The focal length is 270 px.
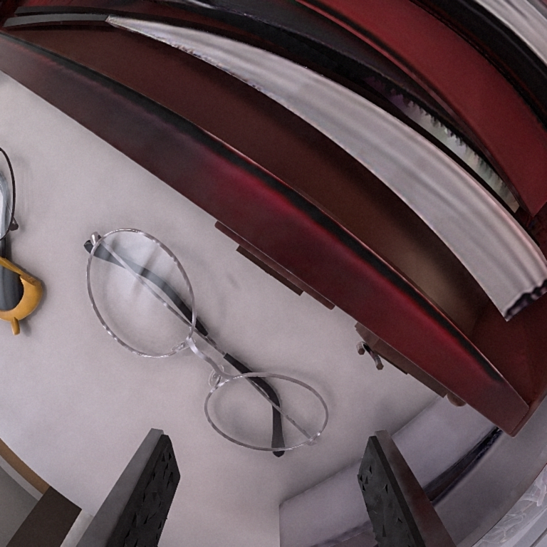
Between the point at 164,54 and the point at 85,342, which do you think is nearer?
the point at 164,54

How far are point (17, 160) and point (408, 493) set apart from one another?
0.693 ft

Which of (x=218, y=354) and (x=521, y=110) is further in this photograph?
(x=218, y=354)

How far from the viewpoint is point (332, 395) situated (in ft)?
0.37

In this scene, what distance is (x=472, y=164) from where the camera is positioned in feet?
0.25

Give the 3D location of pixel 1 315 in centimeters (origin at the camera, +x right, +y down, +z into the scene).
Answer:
(-15.4, 2.4, 9.8)

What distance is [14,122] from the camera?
0.09 meters

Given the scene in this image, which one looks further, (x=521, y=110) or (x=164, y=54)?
(x=164, y=54)

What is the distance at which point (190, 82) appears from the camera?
0.08 metres

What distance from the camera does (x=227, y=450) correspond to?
118 millimetres

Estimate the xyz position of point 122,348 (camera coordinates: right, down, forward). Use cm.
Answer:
(-6.9, 3.4, 10.8)

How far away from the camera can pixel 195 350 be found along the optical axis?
0.302 ft

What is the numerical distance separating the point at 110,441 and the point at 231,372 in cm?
9.7

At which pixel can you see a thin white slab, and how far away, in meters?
(335,110), 0.061 meters

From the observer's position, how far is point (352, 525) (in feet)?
0.27

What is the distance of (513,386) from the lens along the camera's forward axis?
61 millimetres

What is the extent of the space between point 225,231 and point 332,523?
143 mm

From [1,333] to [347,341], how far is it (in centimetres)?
20.3
